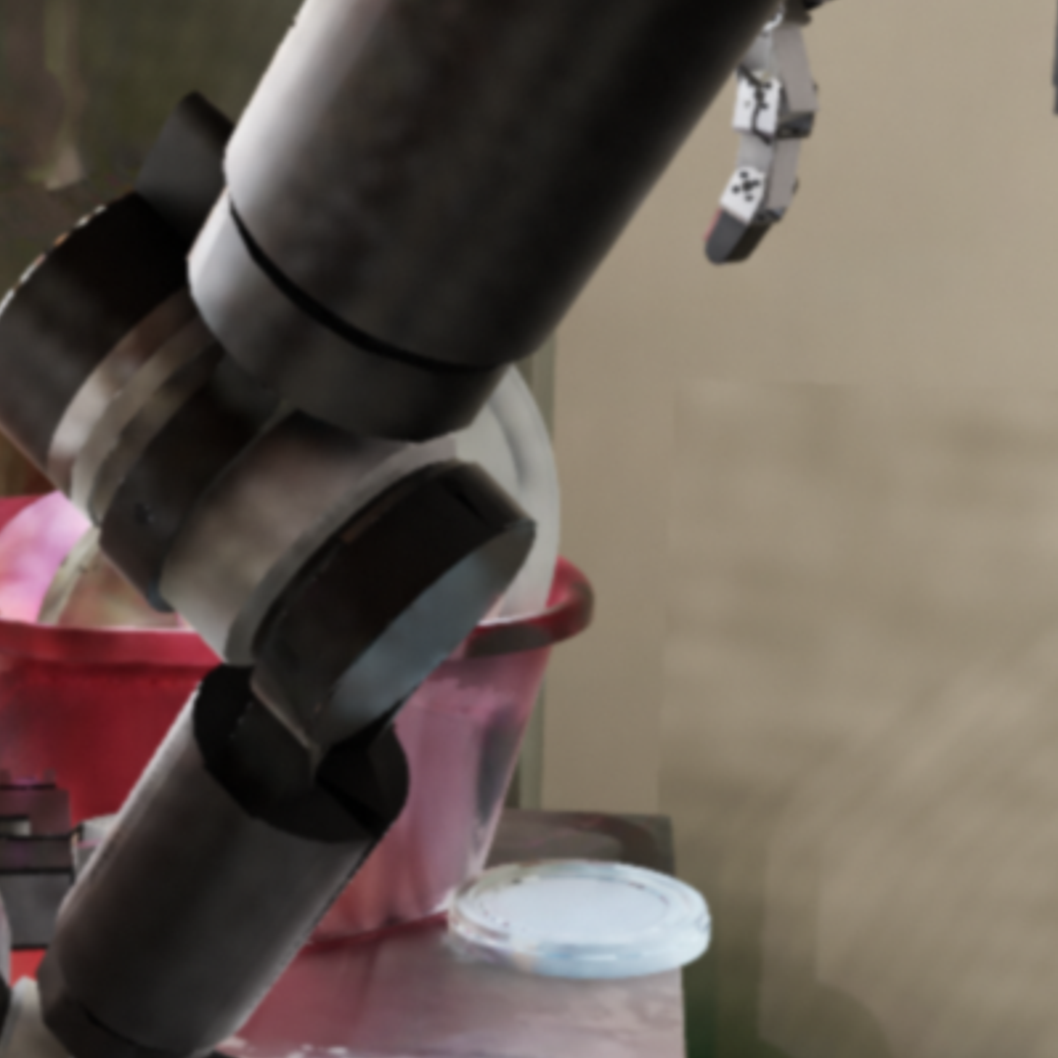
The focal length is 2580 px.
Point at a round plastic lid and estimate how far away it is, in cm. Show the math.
Location: (571, 908)
Edges: (448, 918), (709, 918)
Size in the image = 709 - 448 = 261 px
Real size ≈ 15.4 cm
Distance from the camera = focal length * real size / size in the image = 2580 * 15.4 / 261 = 152.2 cm
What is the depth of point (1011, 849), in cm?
289.1
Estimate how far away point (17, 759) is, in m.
1.456
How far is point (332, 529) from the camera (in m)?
0.758
